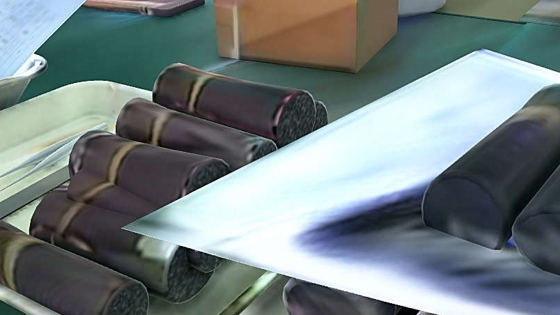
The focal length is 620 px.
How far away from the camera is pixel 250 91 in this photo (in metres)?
0.35

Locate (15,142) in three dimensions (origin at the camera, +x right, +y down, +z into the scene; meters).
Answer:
(-0.207, -0.011, 0.500)

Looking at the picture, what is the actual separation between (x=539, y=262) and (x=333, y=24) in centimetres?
44.9

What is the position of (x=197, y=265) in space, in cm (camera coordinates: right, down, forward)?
(-4.0, 5.2, 30.0)

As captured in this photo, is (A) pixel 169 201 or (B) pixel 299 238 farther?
(A) pixel 169 201

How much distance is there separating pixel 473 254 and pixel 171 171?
159 mm

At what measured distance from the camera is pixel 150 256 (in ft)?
0.97

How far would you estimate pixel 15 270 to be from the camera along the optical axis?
0.972 feet

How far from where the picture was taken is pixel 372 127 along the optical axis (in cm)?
29.0

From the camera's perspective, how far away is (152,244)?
0.976 ft

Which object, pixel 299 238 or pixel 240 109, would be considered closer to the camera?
pixel 299 238

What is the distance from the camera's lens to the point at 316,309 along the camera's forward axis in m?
0.21

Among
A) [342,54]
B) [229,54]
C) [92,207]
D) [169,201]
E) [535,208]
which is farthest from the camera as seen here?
[229,54]

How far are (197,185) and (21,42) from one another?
1.079ft

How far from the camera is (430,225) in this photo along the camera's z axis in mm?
222

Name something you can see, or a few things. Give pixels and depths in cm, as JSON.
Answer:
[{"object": "metal strip", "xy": [21, 199], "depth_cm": 42.1}]

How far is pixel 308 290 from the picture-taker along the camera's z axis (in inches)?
8.17

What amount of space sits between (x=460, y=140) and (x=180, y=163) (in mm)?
136
